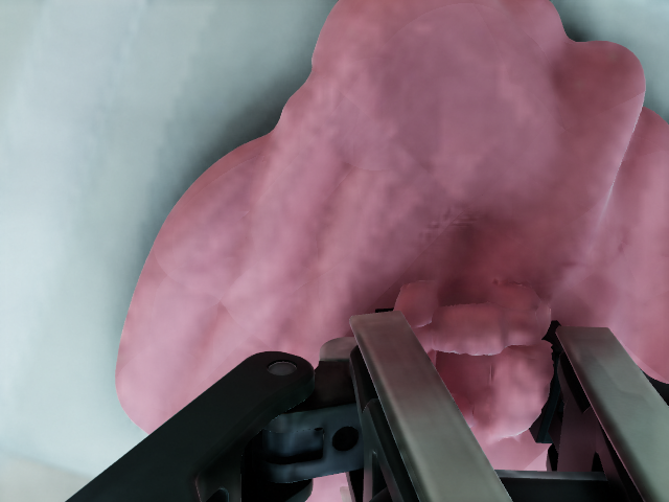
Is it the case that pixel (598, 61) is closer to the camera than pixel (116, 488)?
No
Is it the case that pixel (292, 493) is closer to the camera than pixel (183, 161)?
Yes
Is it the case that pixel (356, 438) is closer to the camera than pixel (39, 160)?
Yes
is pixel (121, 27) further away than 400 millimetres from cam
No
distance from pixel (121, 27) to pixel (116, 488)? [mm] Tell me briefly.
Going straight from pixel (121, 27) to pixel (116, 488) covers 110 millimetres.
